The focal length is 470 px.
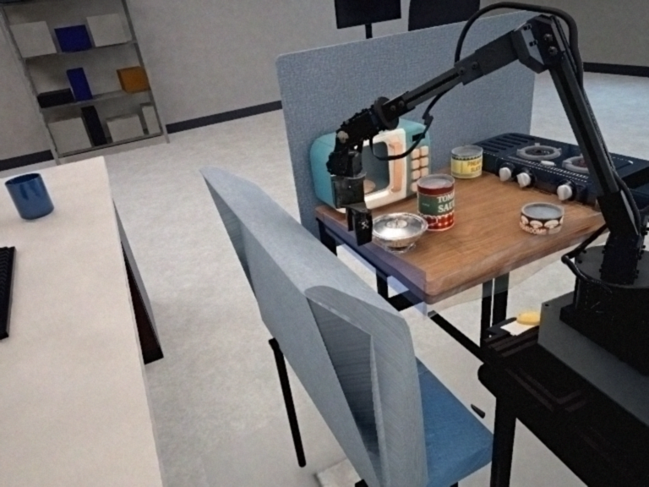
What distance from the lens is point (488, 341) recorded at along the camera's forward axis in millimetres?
615

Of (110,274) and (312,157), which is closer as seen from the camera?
(110,274)

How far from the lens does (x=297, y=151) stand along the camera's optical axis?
0.945 metres

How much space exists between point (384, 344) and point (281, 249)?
178mm

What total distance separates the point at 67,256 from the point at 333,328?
0.678 m

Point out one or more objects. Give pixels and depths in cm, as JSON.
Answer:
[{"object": "silver cookware", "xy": [406, 227], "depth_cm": 77.7}, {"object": "blue mug", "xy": [25, 194], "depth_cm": 112.5}]

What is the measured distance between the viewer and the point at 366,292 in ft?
1.846

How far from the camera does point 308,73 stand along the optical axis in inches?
35.23

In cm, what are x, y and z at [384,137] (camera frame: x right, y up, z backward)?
(11.5, 20.2, -89.1)

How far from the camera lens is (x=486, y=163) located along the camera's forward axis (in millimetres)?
1049

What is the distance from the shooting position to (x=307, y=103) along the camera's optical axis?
0.916 meters

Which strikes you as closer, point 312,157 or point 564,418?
point 564,418

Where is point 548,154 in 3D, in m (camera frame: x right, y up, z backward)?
(0.470, 0.187, -0.979)

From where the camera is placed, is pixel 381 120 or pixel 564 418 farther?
pixel 381 120

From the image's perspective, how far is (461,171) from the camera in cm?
102.4

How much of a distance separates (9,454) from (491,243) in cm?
71.6

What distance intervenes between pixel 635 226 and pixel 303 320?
0.476m

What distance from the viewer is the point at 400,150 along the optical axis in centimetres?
89.9
